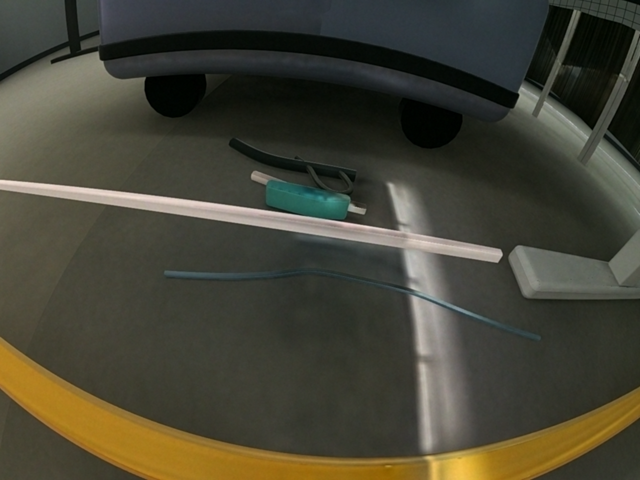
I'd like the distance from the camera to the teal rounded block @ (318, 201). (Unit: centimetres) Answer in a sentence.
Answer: The teal rounded block @ (318, 201) lies at roughly 29.5 centimeters from the camera.
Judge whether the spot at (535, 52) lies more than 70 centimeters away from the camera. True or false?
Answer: True.
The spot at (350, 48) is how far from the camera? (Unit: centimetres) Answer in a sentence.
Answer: In camera coordinates, the spot at (350, 48) has a depth of 31.0 centimeters.
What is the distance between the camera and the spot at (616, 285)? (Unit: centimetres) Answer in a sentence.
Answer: The range from the camera to the spot at (616, 285) is 27.9 centimeters.
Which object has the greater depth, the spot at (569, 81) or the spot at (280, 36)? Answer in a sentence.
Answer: Measured from the camera, the farther of the spot at (569, 81) and the spot at (280, 36) is the spot at (569, 81).
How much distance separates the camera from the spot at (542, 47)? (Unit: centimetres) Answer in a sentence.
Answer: Measured from the camera, the spot at (542, 47) is 91.6 centimeters away.
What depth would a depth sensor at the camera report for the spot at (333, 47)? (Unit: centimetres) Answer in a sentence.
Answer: The range from the camera to the spot at (333, 47) is 31.0 centimeters.
